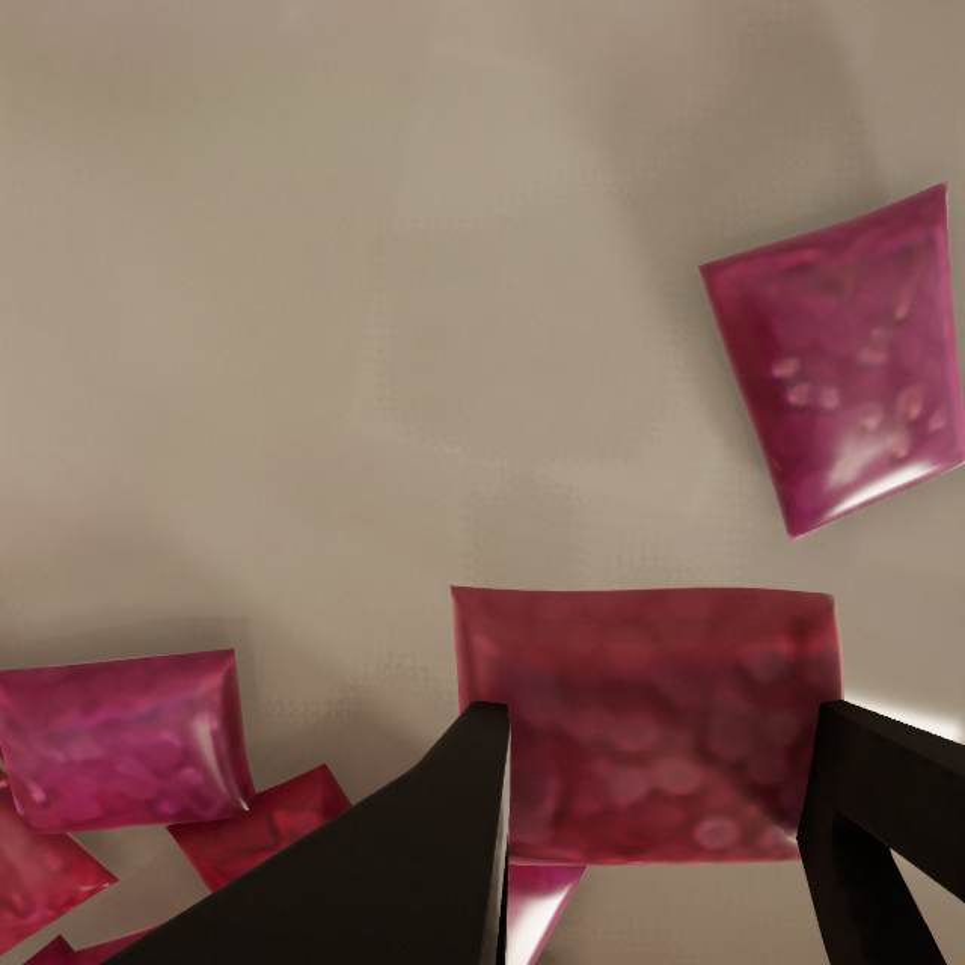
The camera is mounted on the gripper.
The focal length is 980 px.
Q1. Find the gripper-frame vertical offset from the pointing axis to the magenta packet at 866,401. I need it in centimeters. Leave out the unit. Positive means down.
A1. -2.5

Q2. How far forward along the approach axis does the magenta packet at 866,401 sit relative to the gripper's fingertips in centimeters? Leave out the unit.
A2. 5.8

Q3. Does aligning the hand with the magenta packet at 866,401 involve moving right? (Y/N)
A3. Y

